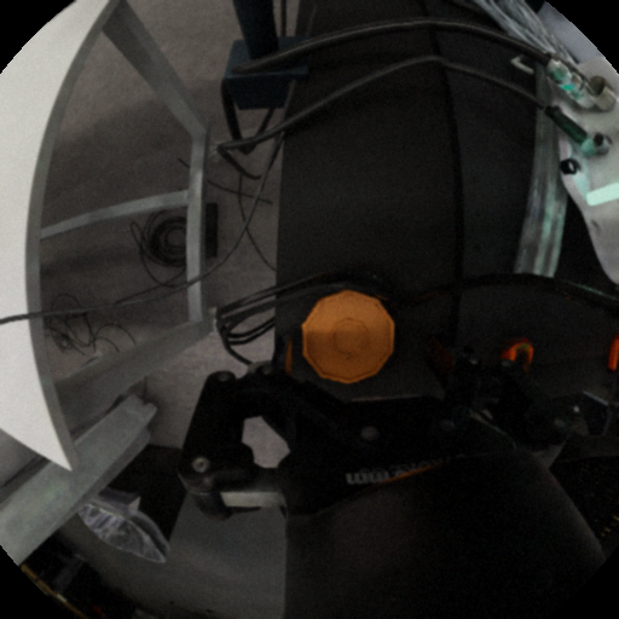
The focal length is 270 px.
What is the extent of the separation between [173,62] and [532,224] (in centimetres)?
151.2

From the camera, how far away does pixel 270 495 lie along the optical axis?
0.07 metres

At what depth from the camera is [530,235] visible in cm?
15.0

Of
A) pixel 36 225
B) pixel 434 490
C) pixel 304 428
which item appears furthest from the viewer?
pixel 36 225

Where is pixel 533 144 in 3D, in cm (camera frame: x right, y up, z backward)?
(19.7, 14.5, -14.4)

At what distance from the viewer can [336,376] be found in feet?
0.58

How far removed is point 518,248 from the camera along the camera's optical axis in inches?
6.15

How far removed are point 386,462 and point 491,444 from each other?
1.49 inches

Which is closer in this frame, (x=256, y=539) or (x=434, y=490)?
(x=434, y=490)

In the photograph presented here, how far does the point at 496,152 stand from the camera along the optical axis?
0.485 ft

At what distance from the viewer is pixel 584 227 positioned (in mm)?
153

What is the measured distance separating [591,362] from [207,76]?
4.762 ft

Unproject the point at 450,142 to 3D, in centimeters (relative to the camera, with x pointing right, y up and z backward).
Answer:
(10.9, 13.0, -16.0)

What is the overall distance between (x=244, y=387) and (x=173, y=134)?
1163 millimetres

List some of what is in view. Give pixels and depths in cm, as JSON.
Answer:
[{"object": "thick black cable", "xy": [267, 61], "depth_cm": 13.0}, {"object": "light orange cap", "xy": [360, 334], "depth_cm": 17.3}]

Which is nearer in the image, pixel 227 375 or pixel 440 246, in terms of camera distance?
pixel 227 375

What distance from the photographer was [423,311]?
0.18 meters

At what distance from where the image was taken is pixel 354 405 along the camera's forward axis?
94mm
